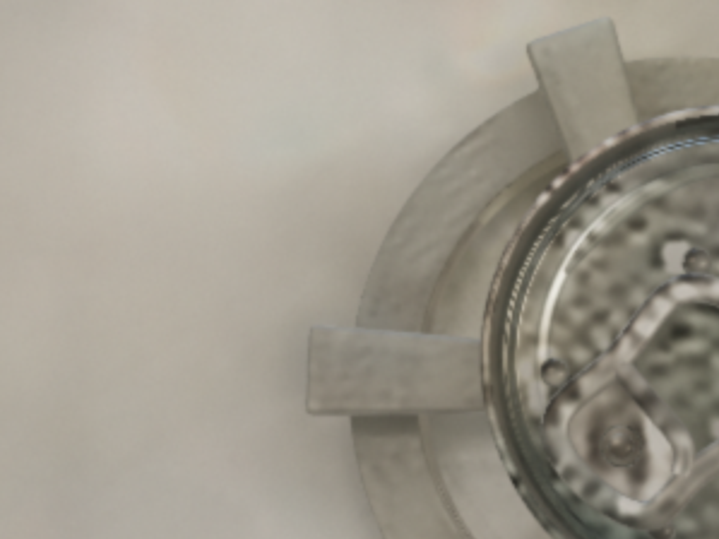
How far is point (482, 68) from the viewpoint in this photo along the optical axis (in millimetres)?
305

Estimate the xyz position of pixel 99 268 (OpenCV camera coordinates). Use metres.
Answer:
(-0.056, 0.000, 0.316)

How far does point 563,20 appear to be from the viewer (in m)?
0.303

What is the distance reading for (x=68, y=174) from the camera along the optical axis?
32.0cm

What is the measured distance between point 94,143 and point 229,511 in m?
0.085

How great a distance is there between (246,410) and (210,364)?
0.013 m

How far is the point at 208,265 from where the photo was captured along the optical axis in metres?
0.312

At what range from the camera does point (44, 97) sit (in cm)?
32.3

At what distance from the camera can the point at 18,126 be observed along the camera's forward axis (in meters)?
0.324

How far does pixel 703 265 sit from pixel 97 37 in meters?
0.173

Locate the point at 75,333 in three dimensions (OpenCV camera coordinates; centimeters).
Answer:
(-6.1, 1.4, 31.6)

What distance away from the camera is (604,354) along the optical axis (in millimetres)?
196

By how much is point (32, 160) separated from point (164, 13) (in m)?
0.044

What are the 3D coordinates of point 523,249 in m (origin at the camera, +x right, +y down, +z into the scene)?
(0.022, -0.003, 0.199)

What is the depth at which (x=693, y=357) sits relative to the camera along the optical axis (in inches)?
7.67

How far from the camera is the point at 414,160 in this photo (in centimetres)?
30.6
